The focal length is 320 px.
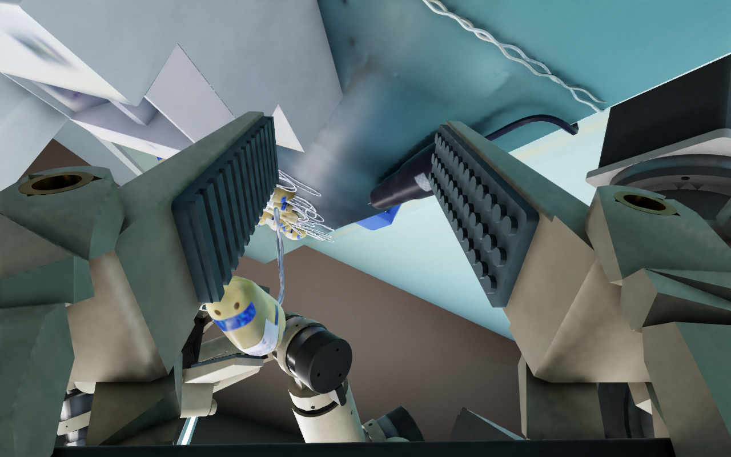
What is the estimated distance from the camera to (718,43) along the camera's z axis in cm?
16.0

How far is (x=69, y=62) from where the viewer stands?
0.121 m

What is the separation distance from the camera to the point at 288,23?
0.208 meters

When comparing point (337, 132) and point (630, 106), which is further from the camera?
point (630, 106)

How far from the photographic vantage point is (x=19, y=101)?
204 millimetres

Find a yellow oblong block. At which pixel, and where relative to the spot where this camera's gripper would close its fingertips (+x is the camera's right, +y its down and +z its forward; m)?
(246, 316), offset (-0.063, 0.072, 0.082)

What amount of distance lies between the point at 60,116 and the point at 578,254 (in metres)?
0.333

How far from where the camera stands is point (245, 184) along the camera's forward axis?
0.066 m

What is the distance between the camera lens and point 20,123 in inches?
8.28

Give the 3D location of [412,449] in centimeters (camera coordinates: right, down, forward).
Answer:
(0.3, 1.2, 1.8)

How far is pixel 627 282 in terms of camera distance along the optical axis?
28mm

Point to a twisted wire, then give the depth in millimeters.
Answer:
(531, 69), 201 millimeters

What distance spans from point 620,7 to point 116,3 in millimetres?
226

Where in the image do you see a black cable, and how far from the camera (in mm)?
(501, 131), 238 mm

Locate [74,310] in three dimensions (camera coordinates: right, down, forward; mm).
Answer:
(-33, 9, 36)

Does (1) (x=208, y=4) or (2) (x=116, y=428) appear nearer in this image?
(2) (x=116, y=428)

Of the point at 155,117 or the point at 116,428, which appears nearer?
the point at 116,428

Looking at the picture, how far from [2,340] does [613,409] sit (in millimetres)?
386

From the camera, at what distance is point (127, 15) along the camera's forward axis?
0.124m

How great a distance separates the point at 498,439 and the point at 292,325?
0.301m
